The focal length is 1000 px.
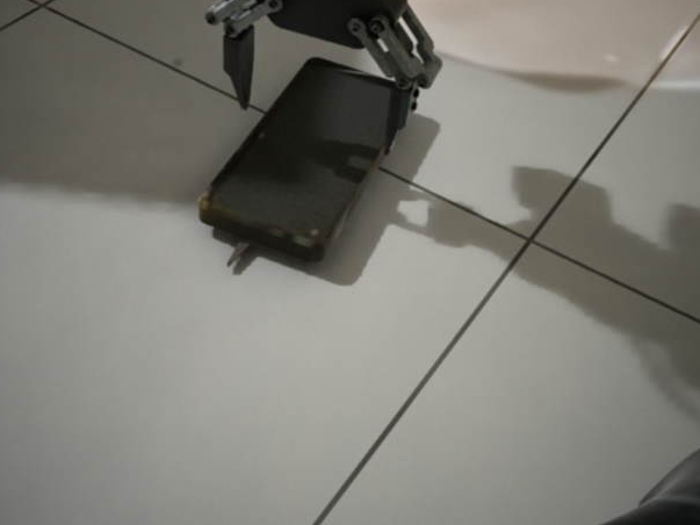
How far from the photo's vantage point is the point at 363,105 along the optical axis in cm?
70.5

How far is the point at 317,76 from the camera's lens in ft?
2.376

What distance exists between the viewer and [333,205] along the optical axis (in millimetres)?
630

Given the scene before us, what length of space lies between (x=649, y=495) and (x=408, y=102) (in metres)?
0.281

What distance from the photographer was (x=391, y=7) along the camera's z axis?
570 mm

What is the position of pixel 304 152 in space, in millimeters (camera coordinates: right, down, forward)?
(-30, -73, 663)

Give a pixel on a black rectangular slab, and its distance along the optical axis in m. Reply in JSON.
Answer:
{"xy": [297, 148], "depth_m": 0.666}

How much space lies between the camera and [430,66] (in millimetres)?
594

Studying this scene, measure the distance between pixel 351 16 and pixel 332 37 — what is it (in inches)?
0.80

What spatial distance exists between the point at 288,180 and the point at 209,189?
0.167 ft

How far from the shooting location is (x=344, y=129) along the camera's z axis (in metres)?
0.684

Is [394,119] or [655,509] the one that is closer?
[655,509]

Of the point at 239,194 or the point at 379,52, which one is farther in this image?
the point at 239,194

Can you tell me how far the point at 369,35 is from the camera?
577 mm

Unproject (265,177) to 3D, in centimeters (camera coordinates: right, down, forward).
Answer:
(-5.5, -5.5, 64.3)

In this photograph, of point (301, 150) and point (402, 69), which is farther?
point (301, 150)

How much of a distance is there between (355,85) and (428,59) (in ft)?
0.422

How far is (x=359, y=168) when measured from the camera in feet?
2.154
